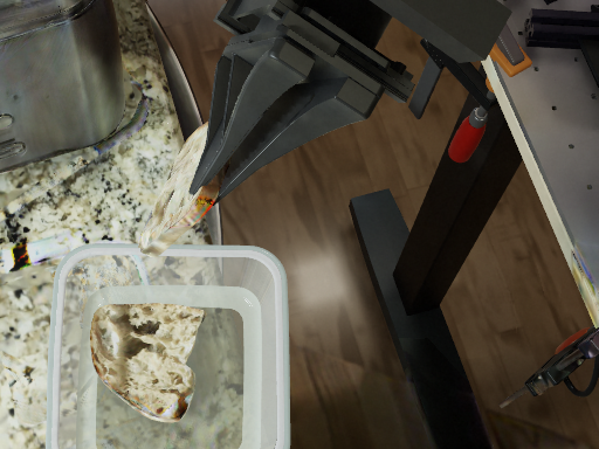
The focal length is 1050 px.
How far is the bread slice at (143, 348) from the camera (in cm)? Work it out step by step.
True size ≈ 8.0 cm
Endpoints: (134, 410), (151, 302)
Apparent size = √((151 - 134)² + (410 - 302)²) = 109 px
Depth = focal length × true size / apparent size = 1050 × 8.0 / 109 = 77.1 cm
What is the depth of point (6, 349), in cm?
77.2
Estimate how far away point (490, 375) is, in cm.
175.1
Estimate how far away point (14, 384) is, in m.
0.762
